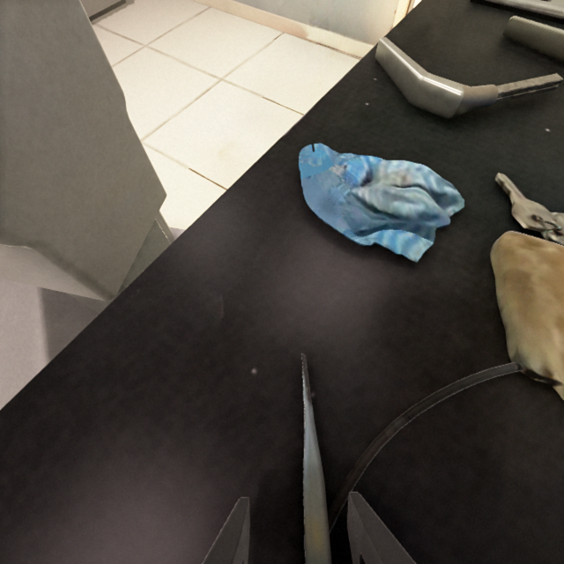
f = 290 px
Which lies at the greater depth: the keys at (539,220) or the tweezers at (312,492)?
the keys
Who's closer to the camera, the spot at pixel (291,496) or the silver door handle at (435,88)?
the spot at pixel (291,496)
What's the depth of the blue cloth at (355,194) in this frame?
16.2 cm
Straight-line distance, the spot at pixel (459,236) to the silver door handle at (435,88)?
10.7 cm
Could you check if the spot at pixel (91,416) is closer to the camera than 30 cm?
yes
